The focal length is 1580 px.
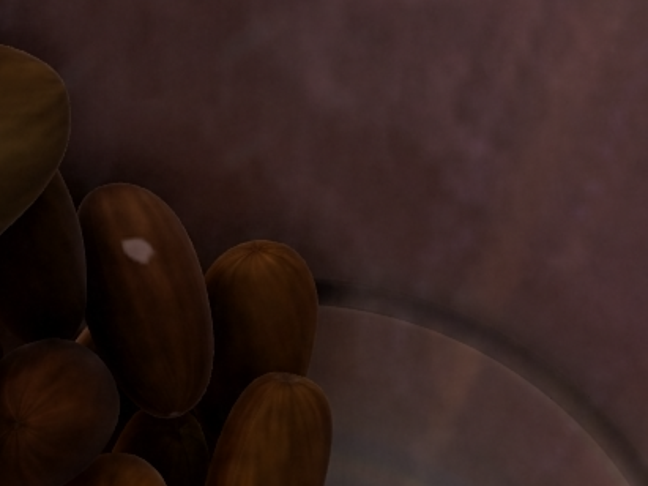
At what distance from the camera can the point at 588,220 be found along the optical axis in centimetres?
12.8

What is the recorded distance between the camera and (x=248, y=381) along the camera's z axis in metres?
0.133

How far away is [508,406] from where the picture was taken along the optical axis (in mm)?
150

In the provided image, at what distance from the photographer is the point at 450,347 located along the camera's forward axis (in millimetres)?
148

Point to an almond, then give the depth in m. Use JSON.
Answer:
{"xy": [167, 374], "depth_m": 0.115}

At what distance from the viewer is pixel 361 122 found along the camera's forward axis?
12.9 cm

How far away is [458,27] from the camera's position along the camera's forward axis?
0.389 feet

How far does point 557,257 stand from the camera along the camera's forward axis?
0.438ft

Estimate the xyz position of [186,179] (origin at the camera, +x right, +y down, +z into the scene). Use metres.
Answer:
(-0.011, -0.005, 0.132)

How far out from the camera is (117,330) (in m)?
0.115

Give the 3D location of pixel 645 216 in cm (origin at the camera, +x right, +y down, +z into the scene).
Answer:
(2.5, -0.2, 12.4)
